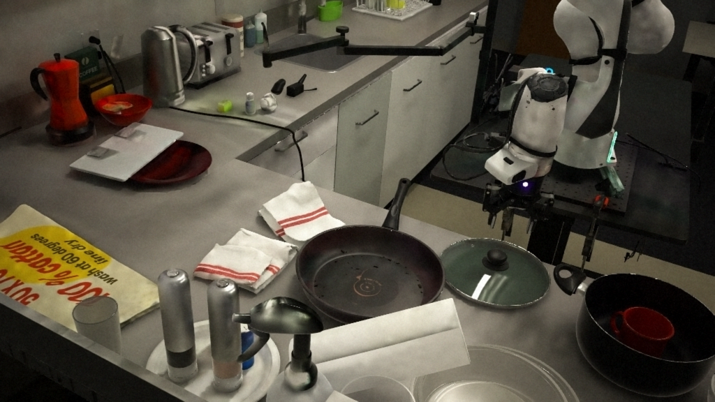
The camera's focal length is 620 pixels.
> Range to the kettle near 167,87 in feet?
About 6.6 ft.
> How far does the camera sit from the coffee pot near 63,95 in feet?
About 5.6 ft.
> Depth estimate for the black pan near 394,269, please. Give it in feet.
About 4.5 ft.
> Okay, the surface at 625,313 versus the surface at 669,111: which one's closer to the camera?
The surface at 625,313.
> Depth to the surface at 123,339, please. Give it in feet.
About 3.8 ft.
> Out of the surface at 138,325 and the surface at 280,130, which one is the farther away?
The surface at 280,130.
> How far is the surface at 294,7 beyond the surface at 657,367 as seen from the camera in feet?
About 6.1 ft.
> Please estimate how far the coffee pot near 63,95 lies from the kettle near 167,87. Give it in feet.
About 1.2 ft.
